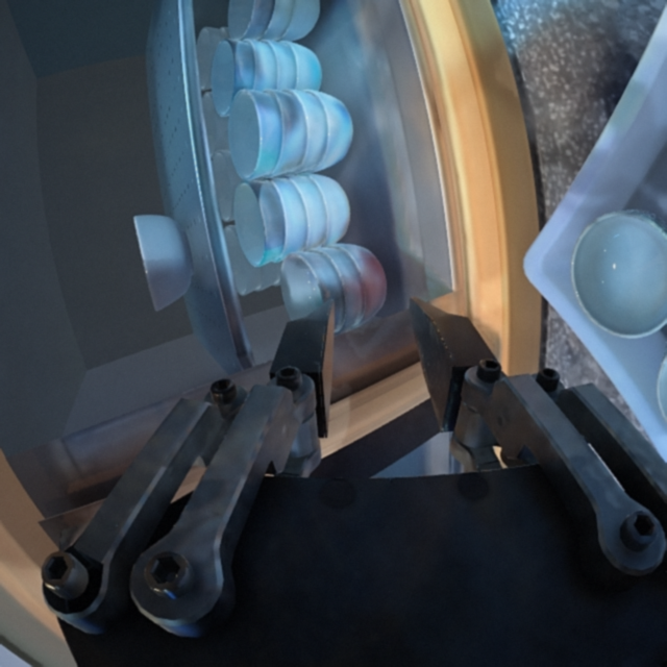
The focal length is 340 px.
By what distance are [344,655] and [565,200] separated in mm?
356

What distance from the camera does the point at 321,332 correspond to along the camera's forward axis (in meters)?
0.091

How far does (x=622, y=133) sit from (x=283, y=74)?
0.381 metres

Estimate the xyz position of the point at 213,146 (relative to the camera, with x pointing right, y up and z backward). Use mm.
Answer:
(-204, 318, -498)

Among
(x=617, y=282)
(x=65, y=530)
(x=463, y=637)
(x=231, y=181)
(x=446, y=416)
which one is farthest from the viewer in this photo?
(x=231, y=181)

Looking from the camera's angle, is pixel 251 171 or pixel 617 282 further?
pixel 251 171

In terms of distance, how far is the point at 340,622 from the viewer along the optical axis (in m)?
0.027

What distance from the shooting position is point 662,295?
21.3cm

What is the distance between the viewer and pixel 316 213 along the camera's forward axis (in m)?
0.397

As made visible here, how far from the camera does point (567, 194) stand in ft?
0.827

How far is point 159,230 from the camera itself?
311 millimetres

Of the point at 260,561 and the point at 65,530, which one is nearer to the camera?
the point at 260,561

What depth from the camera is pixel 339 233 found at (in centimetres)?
43.8

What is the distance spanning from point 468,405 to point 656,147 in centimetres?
40.1

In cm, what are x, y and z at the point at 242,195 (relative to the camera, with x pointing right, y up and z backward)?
(-12.2, 18.5, -42.4)

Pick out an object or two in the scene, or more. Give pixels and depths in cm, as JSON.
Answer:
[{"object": "bowl", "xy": [161, 265], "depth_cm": 31.0}]

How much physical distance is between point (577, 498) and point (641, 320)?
32.5 cm

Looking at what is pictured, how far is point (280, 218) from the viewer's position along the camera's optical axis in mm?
377
